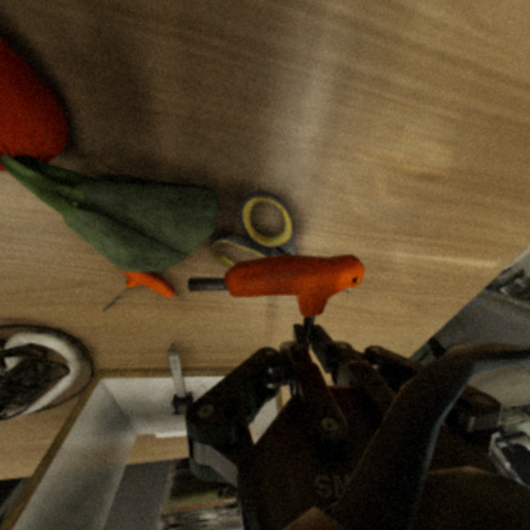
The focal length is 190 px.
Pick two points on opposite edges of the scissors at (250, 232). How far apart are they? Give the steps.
Real size ≈ 5.5 cm
Edges: (244, 197), (255, 253)
Size in pixels = √((255 − 244)² + (253 − 197)²) = 57 px
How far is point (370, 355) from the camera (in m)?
0.12
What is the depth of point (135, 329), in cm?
27.8
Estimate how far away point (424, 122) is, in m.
0.17
